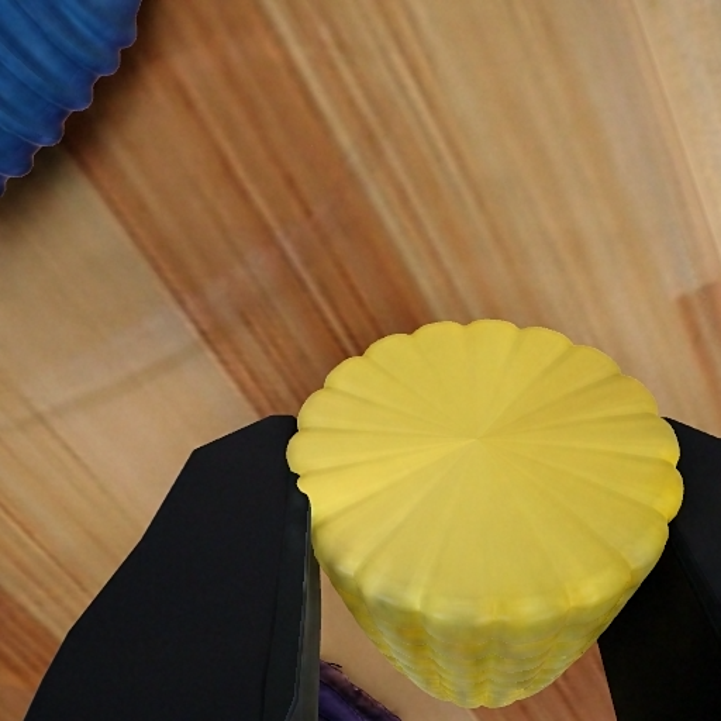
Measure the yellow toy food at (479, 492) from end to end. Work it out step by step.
Physical size ~ 3.2 cm
Edge pixels: (335, 368), (619, 612)
Size in pixels = sqrt((619 - 335)**2 + (612 - 368)**2) = 374 px
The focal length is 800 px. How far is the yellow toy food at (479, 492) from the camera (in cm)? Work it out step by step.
Depth = focal length * physical size / size in pixels = 800 * 3.2 / 374 = 6.8 cm
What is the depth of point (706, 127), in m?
0.096
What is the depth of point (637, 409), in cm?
6.9
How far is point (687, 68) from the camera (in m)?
0.092
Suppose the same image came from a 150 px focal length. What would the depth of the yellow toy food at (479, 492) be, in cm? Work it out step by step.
Depth = focal length * physical size / size in pixels = 150 * 3.2 / 374 = 1.3 cm
